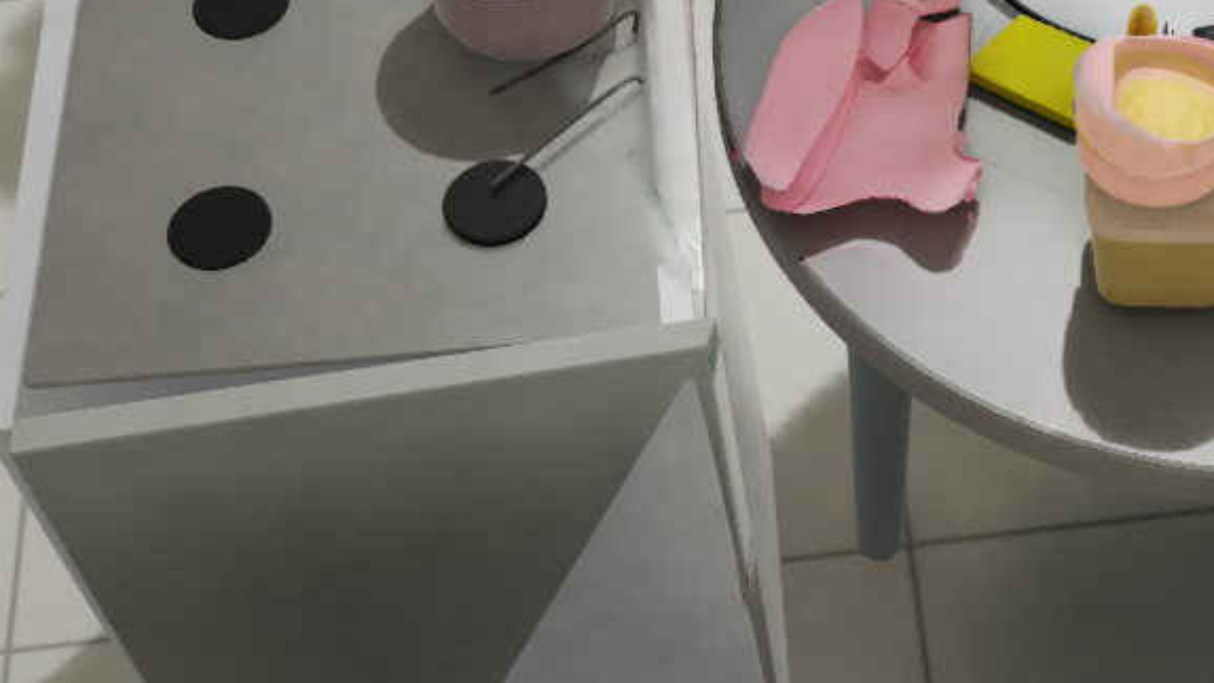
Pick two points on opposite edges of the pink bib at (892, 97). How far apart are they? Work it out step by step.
Physical span ≈ 16.5 cm
Edge pixels: (759, 99), (964, 96)
Span in the image = sqrt((964 - 759)^2 + (99 - 96)^2) = 205 px
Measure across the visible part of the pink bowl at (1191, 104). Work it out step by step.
Physical span ≈ 13.0 cm
Edge pixels: (1162, 36), (1162, 206)
Span in the image = 206 - 36 = 170 px
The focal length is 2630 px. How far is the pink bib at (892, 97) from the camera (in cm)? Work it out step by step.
Distance = focal length * physical span / span in the image = 2630 * 16.5 / 205 = 211.7 cm
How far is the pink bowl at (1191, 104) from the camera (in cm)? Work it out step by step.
Distance = focal length * physical span / span in the image = 2630 * 13.0 / 170 = 201.1 cm
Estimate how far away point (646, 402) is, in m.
1.86
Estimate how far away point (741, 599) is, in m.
2.08
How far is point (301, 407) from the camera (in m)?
1.81
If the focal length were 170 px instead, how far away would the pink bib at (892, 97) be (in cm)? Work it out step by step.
Distance = focal length * physical span / span in the image = 170 * 16.5 / 205 = 13.7 cm
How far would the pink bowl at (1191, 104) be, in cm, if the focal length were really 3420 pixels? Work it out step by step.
Distance = focal length * physical span / span in the image = 3420 * 13.0 / 170 = 261.5 cm
